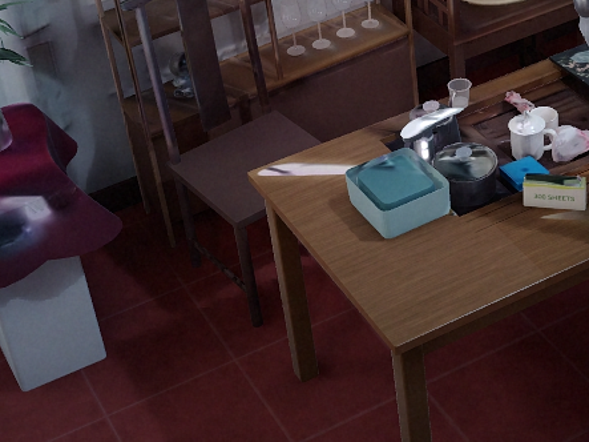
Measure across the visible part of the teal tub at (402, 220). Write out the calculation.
Physical size ≈ 22.5 cm
Edges: (356, 208), (441, 175)
Size in pixels = sqrt((441 - 356)^2 + (208 - 175)^2) = 91 px
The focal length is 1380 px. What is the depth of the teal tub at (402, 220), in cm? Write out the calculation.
Depth = focal length * physical size / size in pixels = 1380 * 22.5 / 91 = 341.2 cm
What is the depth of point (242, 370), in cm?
400.7
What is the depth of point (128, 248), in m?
4.52
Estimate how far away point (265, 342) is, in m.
4.10
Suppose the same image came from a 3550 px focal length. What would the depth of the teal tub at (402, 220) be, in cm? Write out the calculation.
Depth = focal length * physical size / size in pixels = 3550 * 22.5 / 91 = 877.7 cm
